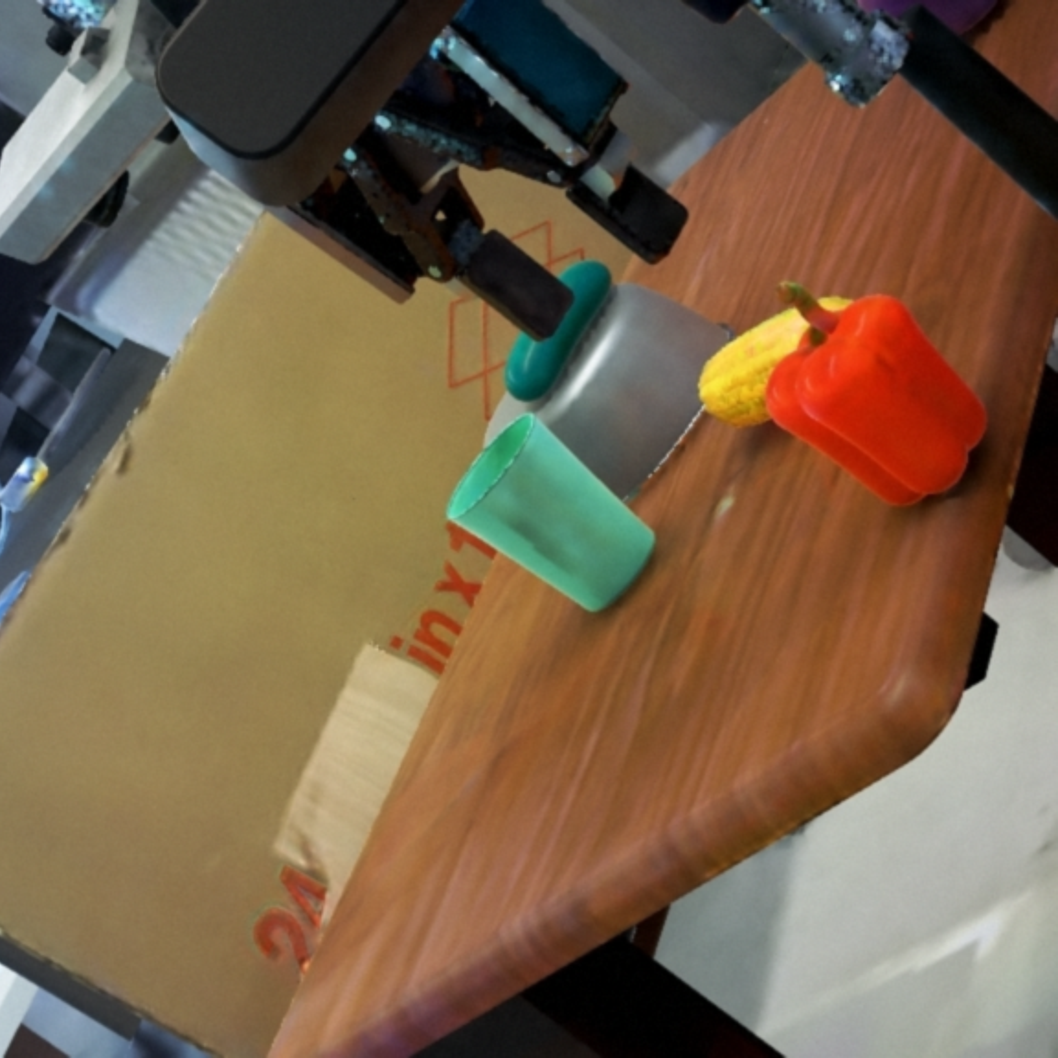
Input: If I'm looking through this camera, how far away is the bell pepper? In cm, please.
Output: 75.3 cm
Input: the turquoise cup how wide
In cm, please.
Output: 4.3 cm
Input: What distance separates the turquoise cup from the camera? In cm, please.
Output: 95.4 cm
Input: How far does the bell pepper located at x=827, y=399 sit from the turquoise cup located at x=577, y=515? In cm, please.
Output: 21.0 cm
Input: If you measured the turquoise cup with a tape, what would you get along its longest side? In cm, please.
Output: 7.8 cm
